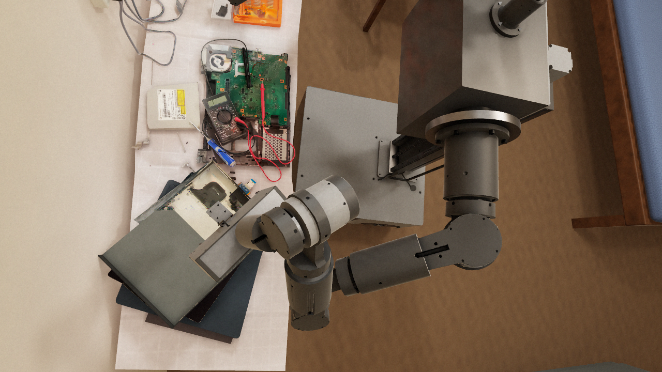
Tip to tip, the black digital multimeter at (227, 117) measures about 0.13 m.
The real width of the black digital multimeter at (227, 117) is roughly 0.07 m.
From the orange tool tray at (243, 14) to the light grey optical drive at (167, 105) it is 0.35 m.
